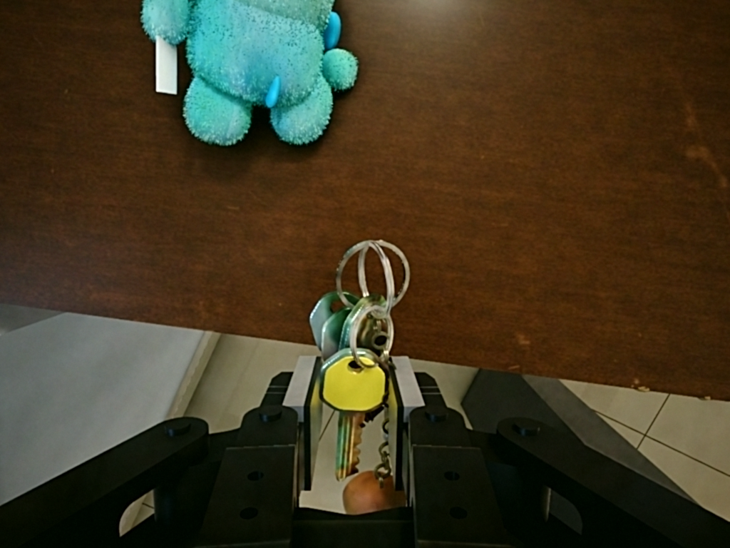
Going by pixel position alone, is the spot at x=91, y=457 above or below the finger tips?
below
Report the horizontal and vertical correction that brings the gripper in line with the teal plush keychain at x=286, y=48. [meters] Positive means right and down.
(-0.026, -0.115)
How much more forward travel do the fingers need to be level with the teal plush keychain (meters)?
0.076
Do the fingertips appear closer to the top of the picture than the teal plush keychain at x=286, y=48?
no
